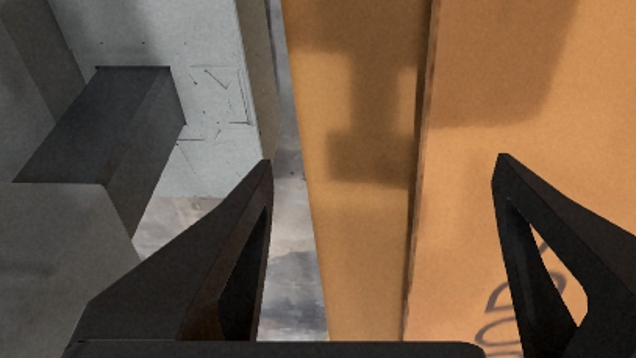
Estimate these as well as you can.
[INFO] the spot at (583,310) depth from viewpoint (mm): 296
[INFO] the spot at (494,132) depth from viewpoint (mm): 182
[INFO] the spot at (388,313) depth from viewpoint (mm): 335
